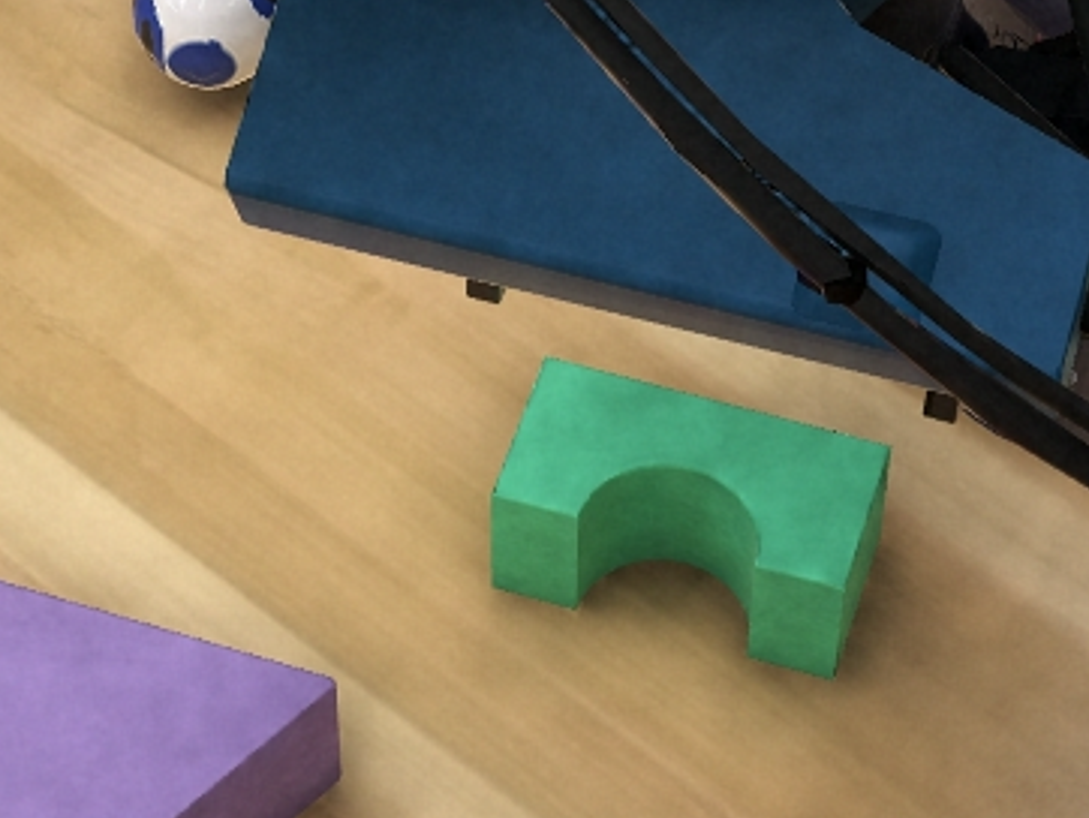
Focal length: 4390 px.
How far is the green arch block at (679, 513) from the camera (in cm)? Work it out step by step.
Real size ≈ 7.6 cm
Opposite edges: (503, 465), (869, 565)
Apparent size = √((869 - 503)² + (565 - 465)²) = 379 px
Distance from the camera = focal length · real size / apparent size = 4390 · 7.6 / 379 = 88.0 cm
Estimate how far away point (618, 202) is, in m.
0.669
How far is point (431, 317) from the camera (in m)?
0.951
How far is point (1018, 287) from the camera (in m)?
0.656
